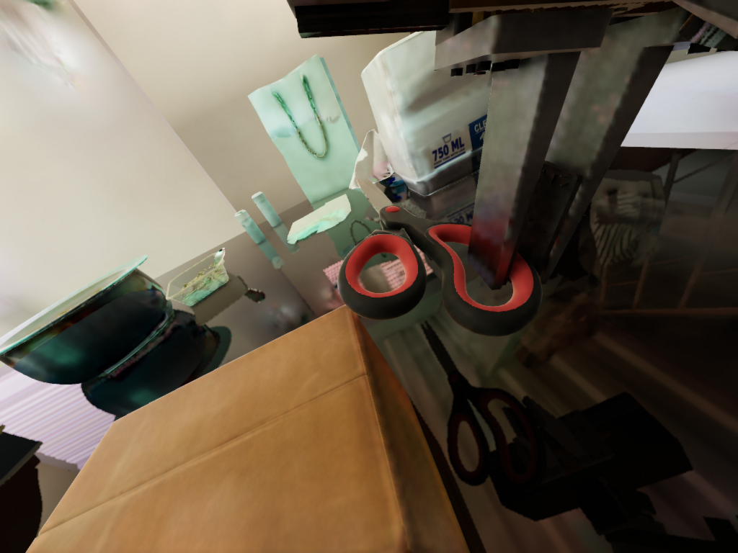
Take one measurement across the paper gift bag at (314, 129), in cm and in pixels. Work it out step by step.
Actual size ≈ 20.4 cm
Edges: (278, 149), (346, 113)
Size in pixels = √((346 - 278)² + (149 - 113)²) = 77 px
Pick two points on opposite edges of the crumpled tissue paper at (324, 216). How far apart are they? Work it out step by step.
Actual size ≈ 16.6 cm
Edges: (287, 235), (350, 204)
Size in pixels = √((350 - 287)² + (235 - 204)²) = 70 px
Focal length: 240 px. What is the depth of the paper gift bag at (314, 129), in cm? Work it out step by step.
Distance from the camera = focal length × actual size / size in pixels = 240 × 20.4 / 77 = 63.6 cm
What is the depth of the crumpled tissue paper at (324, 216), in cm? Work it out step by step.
Distance from the camera = focal length × actual size / size in pixels = 240 × 16.6 / 70 = 56.9 cm
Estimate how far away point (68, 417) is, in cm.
33.8
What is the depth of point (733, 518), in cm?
8.7
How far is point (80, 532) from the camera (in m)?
0.081
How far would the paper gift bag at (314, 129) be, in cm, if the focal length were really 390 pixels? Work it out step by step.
Distance from the camera = focal length × actual size / size in pixels = 390 × 20.4 / 77 = 103.3 cm
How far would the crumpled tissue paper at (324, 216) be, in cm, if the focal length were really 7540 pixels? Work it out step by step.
Distance from the camera = focal length × actual size / size in pixels = 7540 × 16.6 / 70 = 1788.1 cm
